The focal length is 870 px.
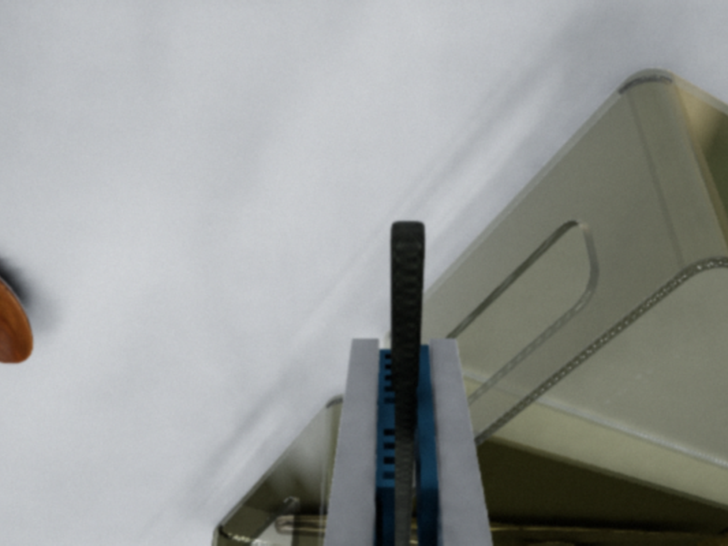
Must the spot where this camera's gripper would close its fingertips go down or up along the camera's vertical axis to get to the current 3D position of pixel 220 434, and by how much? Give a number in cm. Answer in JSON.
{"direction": "down", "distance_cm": 4.8}

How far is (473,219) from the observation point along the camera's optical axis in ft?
0.962

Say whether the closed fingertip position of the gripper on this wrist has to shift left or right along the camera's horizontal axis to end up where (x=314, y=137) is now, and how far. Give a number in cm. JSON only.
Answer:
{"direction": "left", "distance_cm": 2.4}

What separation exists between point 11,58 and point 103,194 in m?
0.054

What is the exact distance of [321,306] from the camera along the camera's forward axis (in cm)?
32.8

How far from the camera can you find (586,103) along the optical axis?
0.257 m

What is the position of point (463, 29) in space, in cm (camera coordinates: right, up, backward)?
(2.7, 6.7, -23.9)

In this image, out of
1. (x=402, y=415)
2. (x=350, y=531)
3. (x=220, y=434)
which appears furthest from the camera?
(x=220, y=434)

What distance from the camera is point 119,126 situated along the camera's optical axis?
26.6 cm

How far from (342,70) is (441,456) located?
0.445 feet

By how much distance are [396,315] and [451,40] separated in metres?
0.117

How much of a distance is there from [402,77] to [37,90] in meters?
0.106

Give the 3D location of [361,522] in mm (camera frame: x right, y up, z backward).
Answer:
(0, -39, -136)

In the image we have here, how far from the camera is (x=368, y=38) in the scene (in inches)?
9.52

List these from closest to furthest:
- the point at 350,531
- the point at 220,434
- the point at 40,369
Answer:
the point at 350,531 < the point at 40,369 < the point at 220,434

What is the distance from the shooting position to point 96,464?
16.32 inches

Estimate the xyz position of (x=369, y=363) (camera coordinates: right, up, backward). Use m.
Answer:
(0.001, -0.018, -0.177)

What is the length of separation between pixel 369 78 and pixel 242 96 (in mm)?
38

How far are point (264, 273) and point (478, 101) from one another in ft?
0.341

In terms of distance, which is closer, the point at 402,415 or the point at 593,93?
the point at 402,415

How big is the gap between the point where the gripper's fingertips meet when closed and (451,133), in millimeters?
103

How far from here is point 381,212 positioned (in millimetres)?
292

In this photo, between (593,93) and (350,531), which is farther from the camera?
(593,93)

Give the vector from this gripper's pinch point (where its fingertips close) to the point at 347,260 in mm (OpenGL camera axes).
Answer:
(-14, 29, -119)

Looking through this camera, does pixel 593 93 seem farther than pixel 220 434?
No

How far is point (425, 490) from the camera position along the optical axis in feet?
0.473

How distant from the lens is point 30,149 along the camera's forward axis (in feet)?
0.896
